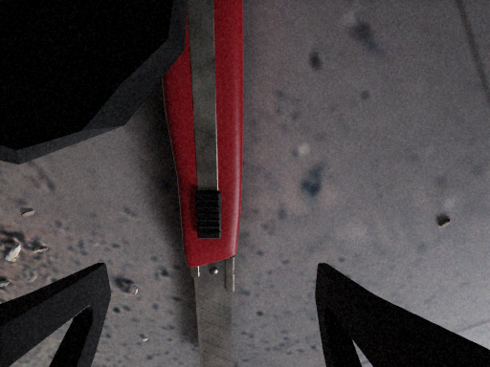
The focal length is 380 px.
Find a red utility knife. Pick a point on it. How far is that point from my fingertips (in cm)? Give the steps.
Where the fingertips would meet: at (212, 279), depth ≈ 12.8 cm
Red utility knife: at (207, 128), depth ≈ 14.7 cm
Ahead = object depth - fingertip depth = 14.7 - 12.8 = 1.9 cm
Right of the fingertips ≈ -0.4 cm
Down from the fingertips ≈ -5.4 cm
Distance = √(ahead² + right² + down²) = √(1.9² + (-0.4)² + (-5.4)²) = 5.7 cm
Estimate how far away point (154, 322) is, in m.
0.23
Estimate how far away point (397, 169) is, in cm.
17.4
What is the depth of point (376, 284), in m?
0.21
